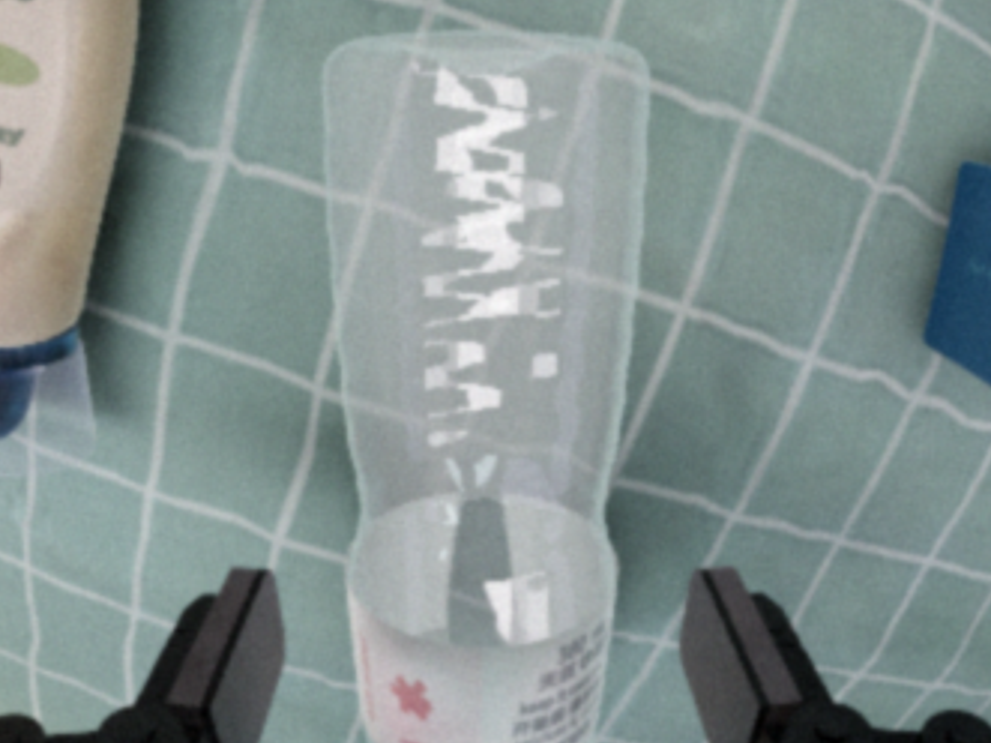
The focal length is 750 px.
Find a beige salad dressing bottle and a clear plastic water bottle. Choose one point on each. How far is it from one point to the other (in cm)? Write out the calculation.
Beige salad dressing bottle: pixel (25, 109), depth ≈ 12.0 cm
Clear plastic water bottle: pixel (504, 390), depth ≈ 11.8 cm
Difference in the image plane ≈ 10.4 cm
Depth difference = 12.0 - 11.8 = 0.2 cm
Total distance = √(difference in the image plane² + depth difference²) = √(10.4² + 0.2²) = 10.4 cm
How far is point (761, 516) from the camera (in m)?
0.191
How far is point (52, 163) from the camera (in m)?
0.127
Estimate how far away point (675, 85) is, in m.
0.158
